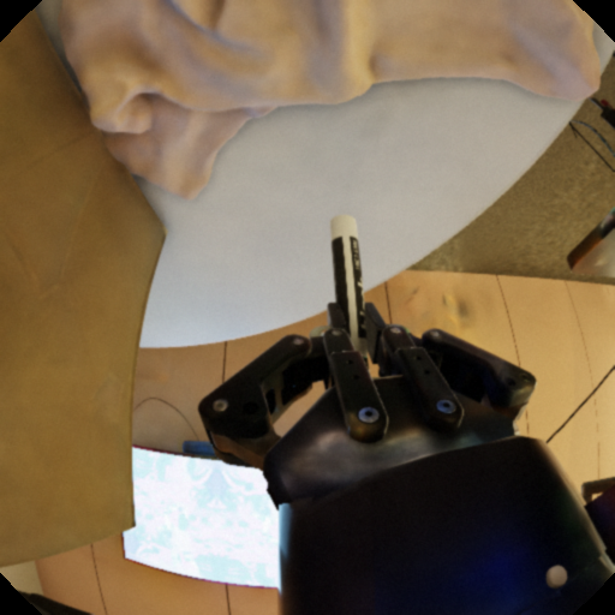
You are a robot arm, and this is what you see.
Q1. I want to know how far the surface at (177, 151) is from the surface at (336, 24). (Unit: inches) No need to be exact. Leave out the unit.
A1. 5

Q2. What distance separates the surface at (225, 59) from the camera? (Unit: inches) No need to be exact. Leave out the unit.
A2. 4

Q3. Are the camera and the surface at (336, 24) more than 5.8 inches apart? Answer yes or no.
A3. No.

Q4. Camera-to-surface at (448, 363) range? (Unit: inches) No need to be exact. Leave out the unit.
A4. 5

